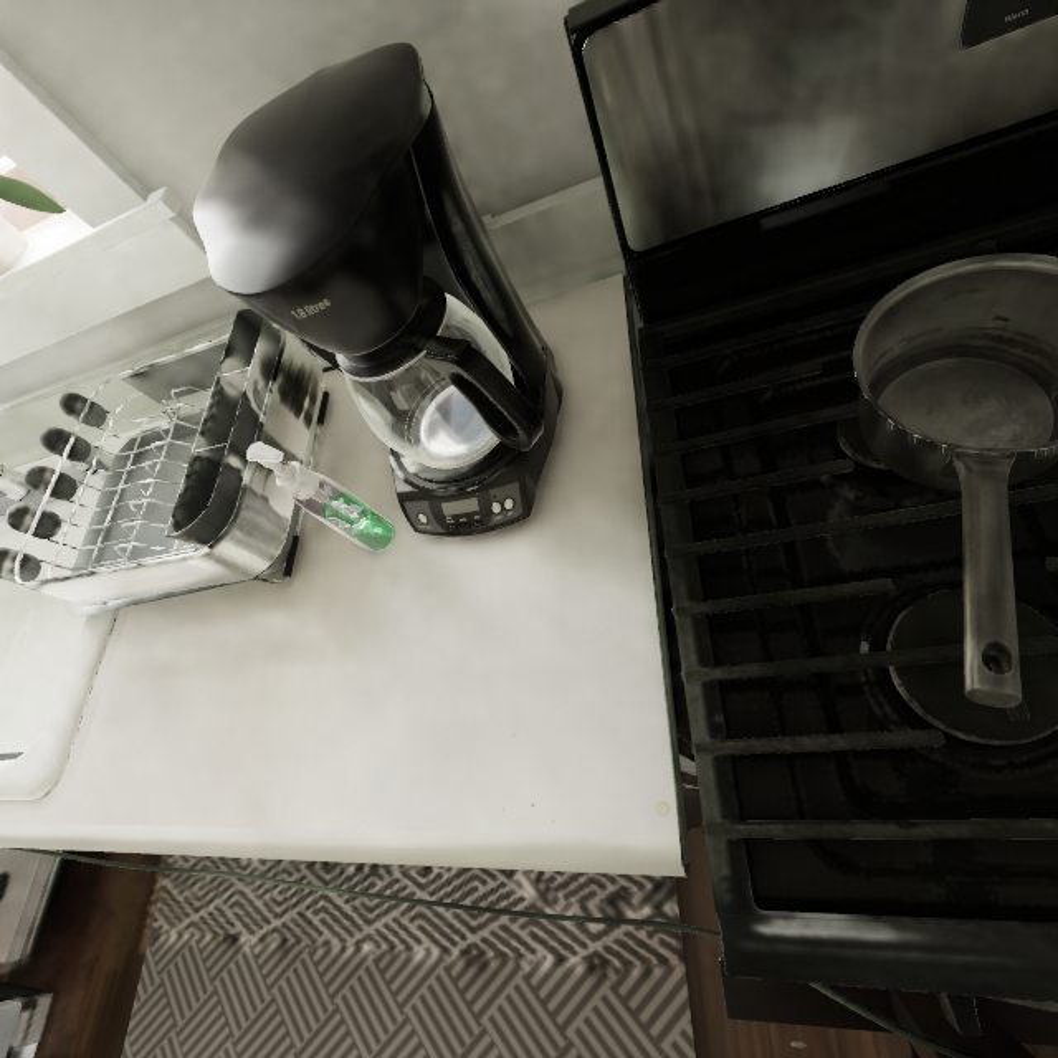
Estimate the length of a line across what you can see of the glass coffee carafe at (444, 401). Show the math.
Physical size ≈ 13.9 cm
Endpoints: (387, 444), (507, 356)
Size in pixels = √((507 − 387)² + (444 − 356)²) = 149 px
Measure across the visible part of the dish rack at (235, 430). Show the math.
Physical size ≈ 6.1 cm
Endpoints: (202, 420), (254, 437)
Size in pixels = √((254 − 202)² + (437 − 420)²) = 55 px
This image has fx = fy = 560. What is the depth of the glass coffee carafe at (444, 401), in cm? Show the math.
Depth = focal length × physical size ÷ size in pixels = 560 × 13.9 ÷ 149 = 52.2 cm
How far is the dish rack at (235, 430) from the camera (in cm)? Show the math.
Depth = focal length × physical size ÷ size in pixels = 560 × 6.1 ÷ 55 = 62.1 cm
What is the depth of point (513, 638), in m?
0.520
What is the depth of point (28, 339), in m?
0.789
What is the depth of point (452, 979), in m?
1.228
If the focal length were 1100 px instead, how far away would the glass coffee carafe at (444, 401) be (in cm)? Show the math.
Depth = focal length × physical size ÷ size in pixels = 1100 × 13.9 ÷ 149 = 102.6 cm
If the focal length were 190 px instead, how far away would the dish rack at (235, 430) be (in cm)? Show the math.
Depth = focal length × physical size ÷ size in pixels = 190 × 6.1 ÷ 55 = 21.1 cm
